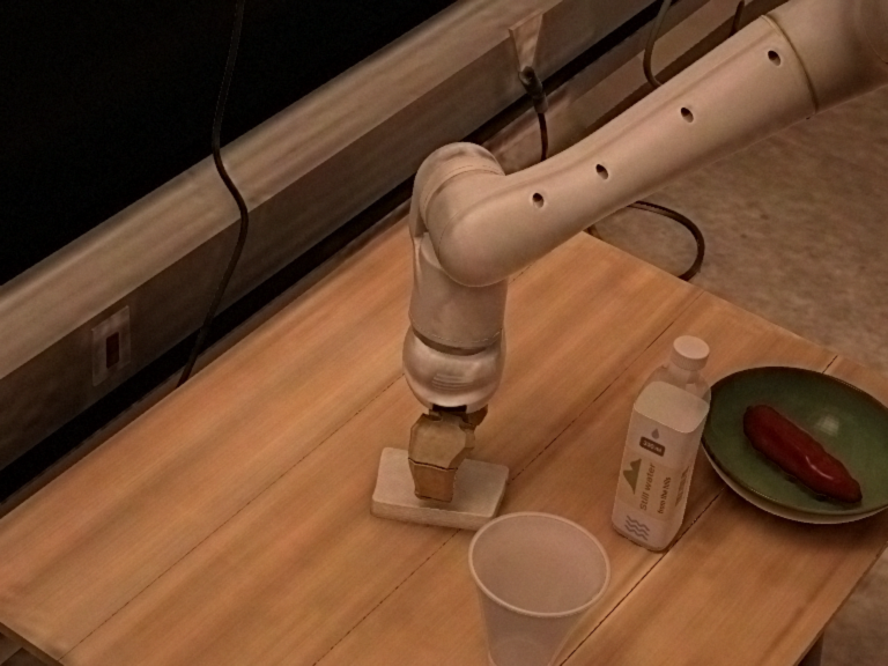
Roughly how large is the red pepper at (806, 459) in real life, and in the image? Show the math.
Physical size ≈ 13.6 cm
Edge pixels: (744, 412), (859, 500)
Apparent size = sqrt((859 - 744)^2 + (500 - 412)^2) = 145 px
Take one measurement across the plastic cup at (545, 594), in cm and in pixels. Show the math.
Physical size ≈ 11.6 cm
Edge pixels: (528, 511), (558, 654)
Apparent size = sqrt((558 - 528)^2 + (654 - 511)^2) = 146 px
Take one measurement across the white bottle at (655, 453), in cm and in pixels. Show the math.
Physical size ≈ 6.4 cm
Edge pixels: (625, 446), (694, 463)
Apparent size = sqrt((694 - 625)^2 + (463 - 446)^2) = 71 px
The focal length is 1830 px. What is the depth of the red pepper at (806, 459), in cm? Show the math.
Distance from the camera = focal length * physical size / apparent size = 1830 * 13.6 / 145 = 171.6 cm
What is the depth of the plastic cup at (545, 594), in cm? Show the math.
Distance from the camera = focal length * physical size / apparent size = 1830 * 11.6 / 146 = 145.4 cm
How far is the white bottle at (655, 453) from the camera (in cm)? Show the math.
Distance from the camera = focal length * physical size / apparent size = 1830 * 6.4 / 71 = 165.0 cm
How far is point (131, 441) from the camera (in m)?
1.656
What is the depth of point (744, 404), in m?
1.743
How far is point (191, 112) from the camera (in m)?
2.107
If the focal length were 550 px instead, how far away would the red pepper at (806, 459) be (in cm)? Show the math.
Distance from the camera = focal length * physical size / apparent size = 550 * 13.6 / 145 = 51.6 cm
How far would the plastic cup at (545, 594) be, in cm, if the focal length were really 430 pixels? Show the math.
Distance from the camera = focal length * physical size / apparent size = 430 * 11.6 / 146 = 34.2 cm
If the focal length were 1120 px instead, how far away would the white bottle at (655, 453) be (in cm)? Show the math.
Distance from the camera = focal length * physical size / apparent size = 1120 * 6.4 / 71 = 101.0 cm
